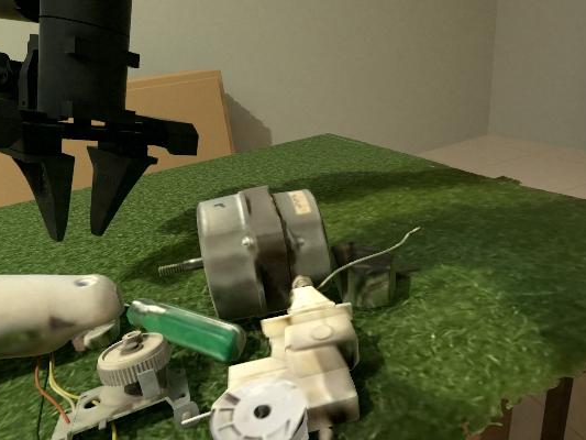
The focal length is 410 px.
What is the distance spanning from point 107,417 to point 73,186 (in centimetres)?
175.2

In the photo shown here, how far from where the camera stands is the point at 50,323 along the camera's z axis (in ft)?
0.842

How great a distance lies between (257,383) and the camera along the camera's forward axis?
209 mm

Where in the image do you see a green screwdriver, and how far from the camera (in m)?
[152, 316], 0.271 m

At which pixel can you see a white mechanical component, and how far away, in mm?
(322,384), 204 mm

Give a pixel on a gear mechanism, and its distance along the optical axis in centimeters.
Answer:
(125, 391), 22.6 centimeters

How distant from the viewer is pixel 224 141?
76.99 inches

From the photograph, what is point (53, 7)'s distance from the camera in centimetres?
26.9

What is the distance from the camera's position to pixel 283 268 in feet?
0.824

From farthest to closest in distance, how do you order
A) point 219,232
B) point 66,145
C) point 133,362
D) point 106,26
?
point 66,145 > point 106,26 > point 219,232 > point 133,362

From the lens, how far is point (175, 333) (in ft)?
0.845

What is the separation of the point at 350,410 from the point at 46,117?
269mm

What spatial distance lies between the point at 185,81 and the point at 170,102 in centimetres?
11.0

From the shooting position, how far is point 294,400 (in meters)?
0.196

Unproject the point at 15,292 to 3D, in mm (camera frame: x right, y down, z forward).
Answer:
(-170, 44, 256)

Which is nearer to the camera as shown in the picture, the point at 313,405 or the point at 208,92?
the point at 313,405

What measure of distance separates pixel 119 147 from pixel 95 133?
0.020 metres

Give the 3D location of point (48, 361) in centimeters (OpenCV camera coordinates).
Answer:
(-15.9, 9.2, 27.2)

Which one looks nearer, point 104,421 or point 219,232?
point 104,421

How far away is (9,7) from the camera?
0.964 ft
